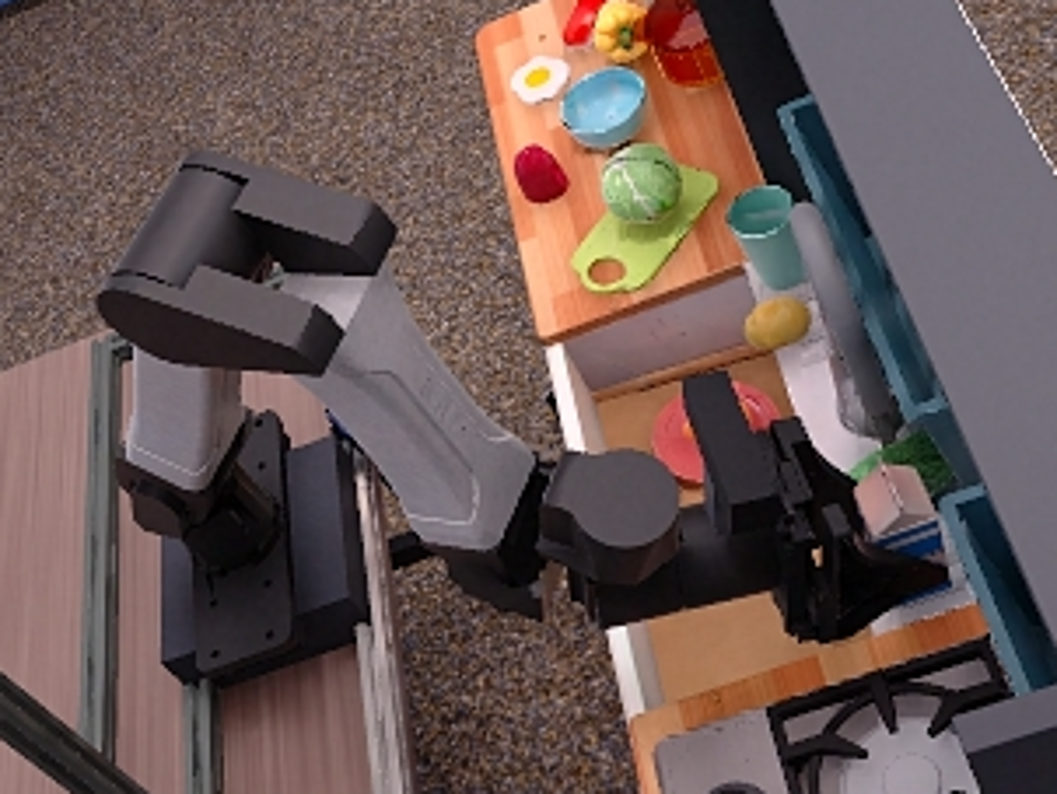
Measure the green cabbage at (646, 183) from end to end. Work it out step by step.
True size ≈ 5.8 cm
Edges: (602, 183), (681, 183)
Size in pixels = 681 - 602 = 79 px
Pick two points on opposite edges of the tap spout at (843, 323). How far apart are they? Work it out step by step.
True size ≈ 13.1 cm
Edges: (794, 203), (880, 415)
Size in pixels = √((880 - 794)² + (415 - 203)²) = 229 px
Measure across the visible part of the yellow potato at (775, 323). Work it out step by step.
True size ≈ 4.5 cm
Edges: (745, 323), (812, 323)
Size in pixels = 812 - 745 = 67 px
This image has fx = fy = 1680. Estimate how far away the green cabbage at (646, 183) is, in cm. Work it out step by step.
Distance from the camera = focal length × true size / size in pixels = 1680 × 5.8 / 79 = 123.3 cm
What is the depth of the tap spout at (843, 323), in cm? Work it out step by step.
Distance from the camera = focal length × true size / size in pixels = 1680 × 13.1 / 229 = 96.1 cm
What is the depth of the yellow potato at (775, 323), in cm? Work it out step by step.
Distance from the camera = focal length × true size / size in pixels = 1680 × 4.5 / 67 = 112.8 cm
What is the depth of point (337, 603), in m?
1.108
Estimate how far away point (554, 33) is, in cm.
148.8
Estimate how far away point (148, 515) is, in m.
1.072
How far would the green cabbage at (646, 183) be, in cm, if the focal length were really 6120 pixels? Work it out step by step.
Distance from the camera = focal length × true size / size in pixels = 6120 × 5.8 / 79 = 449.3 cm
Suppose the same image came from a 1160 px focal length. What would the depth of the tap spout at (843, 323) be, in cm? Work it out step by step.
Distance from the camera = focal length × true size / size in pixels = 1160 × 13.1 / 229 = 66.4 cm
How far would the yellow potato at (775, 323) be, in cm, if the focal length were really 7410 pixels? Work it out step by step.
Distance from the camera = focal length × true size / size in pixels = 7410 × 4.5 / 67 = 497.7 cm
